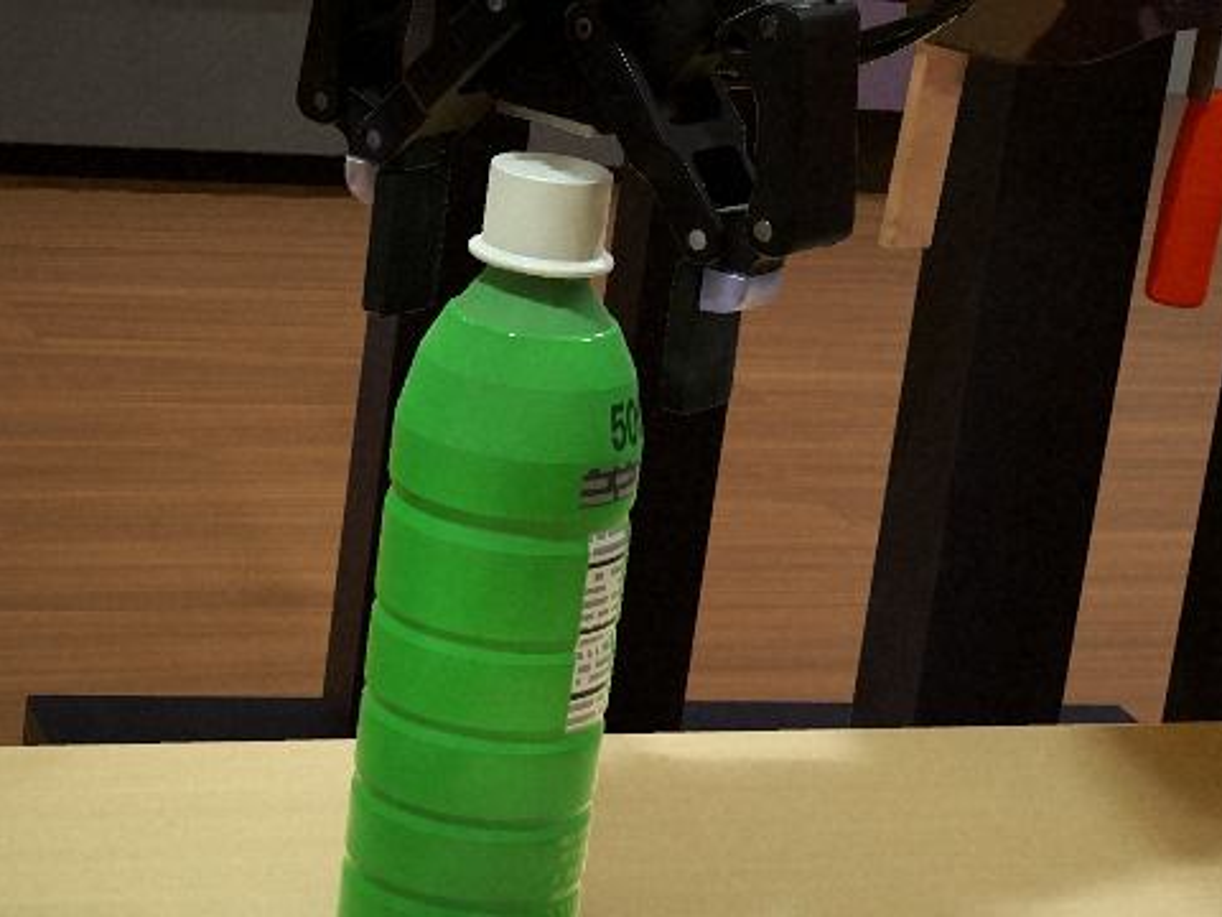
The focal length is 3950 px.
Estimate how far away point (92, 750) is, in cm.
113.2
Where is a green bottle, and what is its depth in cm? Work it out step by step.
Position in the image: (528, 706)
Edge pixels: (374, 585), (618, 614)
Size in pixels = sqrt((618 - 374)**2 + (614 - 585)**2) = 246 px
True size ~ 6.1 cm
Distance from the camera = focal length * true size / size in pixels = 3950 * 6.1 / 246 = 97.9 cm
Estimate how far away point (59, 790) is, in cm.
110.0
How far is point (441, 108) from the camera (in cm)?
97.1
